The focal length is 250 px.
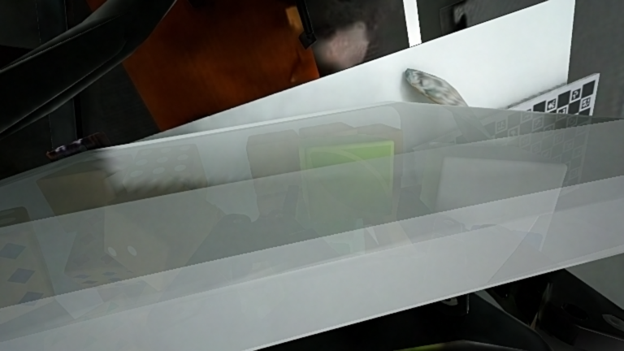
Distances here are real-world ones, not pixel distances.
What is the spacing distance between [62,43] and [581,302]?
139 mm

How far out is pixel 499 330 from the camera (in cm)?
7.0

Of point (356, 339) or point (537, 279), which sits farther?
point (537, 279)

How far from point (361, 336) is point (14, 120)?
0.079 meters

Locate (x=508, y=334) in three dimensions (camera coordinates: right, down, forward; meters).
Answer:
(0.055, 0.044, 0.069)

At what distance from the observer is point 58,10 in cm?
65.4

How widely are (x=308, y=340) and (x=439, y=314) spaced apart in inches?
1.45

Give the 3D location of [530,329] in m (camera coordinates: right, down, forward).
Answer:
(0.063, 0.044, 0.071)

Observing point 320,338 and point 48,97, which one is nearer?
point 48,97

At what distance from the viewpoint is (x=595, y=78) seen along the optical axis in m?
0.338

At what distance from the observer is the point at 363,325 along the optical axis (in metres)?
0.067

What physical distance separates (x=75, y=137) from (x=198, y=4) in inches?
22.05

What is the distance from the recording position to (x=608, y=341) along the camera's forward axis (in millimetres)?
69

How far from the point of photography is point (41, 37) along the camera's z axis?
0.665 m

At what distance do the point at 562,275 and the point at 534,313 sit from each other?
0.020 meters

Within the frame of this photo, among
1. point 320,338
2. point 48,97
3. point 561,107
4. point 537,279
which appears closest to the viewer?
point 48,97

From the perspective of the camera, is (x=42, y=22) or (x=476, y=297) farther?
(x=42, y=22)

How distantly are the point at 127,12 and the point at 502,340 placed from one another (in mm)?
112

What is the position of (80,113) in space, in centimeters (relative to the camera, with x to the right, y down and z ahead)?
(-70.9, -19.0, 75.9)

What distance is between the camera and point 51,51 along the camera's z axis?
3.3cm

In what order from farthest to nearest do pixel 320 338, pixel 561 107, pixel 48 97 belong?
1. pixel 561 107
2. pixel 320 338
3. pixel 48 97

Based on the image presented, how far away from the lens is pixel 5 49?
52.5 cm

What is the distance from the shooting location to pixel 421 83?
0.909ft
